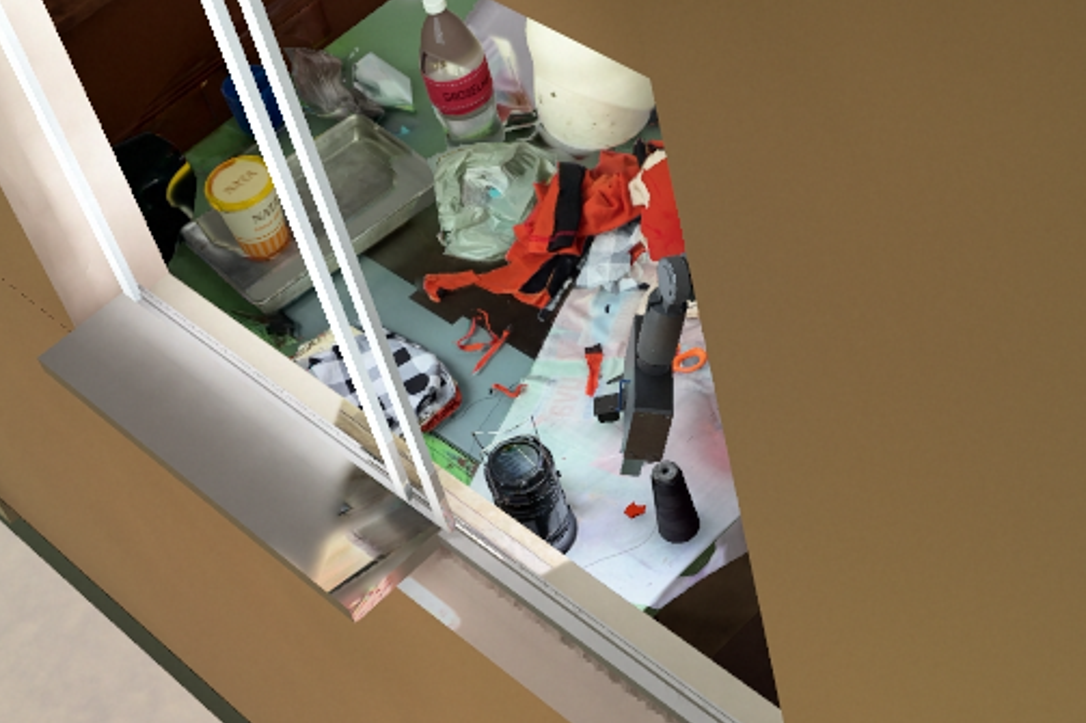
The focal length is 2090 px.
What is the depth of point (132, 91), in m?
3.09
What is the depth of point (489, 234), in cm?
287.8
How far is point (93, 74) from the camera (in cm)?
302.7
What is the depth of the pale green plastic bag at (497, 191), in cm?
305.2
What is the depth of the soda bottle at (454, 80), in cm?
289.4
